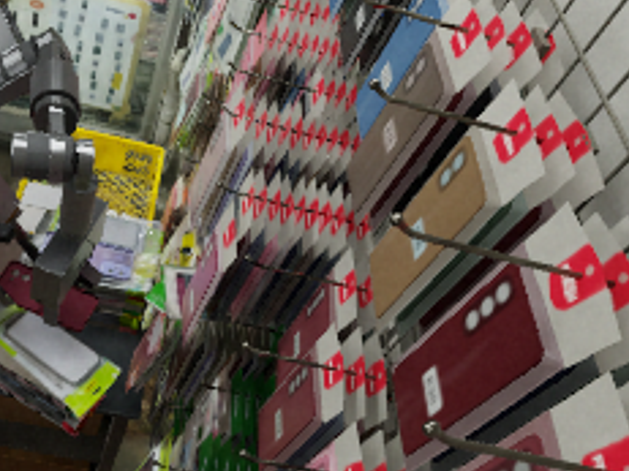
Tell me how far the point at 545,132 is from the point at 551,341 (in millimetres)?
167

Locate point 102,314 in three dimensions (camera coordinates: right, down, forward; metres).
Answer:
(-0.414, 0.154, 1.275)

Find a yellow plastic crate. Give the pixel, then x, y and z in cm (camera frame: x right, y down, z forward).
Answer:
[110,145], at (-53.2, -23.5, 171.8)

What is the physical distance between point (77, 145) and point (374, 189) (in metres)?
0.382

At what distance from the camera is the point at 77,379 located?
1.065 metres

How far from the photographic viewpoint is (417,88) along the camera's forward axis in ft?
2.139

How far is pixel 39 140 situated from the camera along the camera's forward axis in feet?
2.624

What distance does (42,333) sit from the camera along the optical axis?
43.11 inches

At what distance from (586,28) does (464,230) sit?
0.746ft

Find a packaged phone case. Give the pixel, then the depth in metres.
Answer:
[12,338], 1.067 metres

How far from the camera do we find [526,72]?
59.8cm

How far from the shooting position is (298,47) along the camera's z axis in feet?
3.626

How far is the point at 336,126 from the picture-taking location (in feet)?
3.166

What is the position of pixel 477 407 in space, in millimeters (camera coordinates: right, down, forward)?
(104, 115, 482)

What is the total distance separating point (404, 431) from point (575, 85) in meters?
0.324

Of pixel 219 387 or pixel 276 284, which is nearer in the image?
pixel 276 284

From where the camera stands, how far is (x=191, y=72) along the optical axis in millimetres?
1698
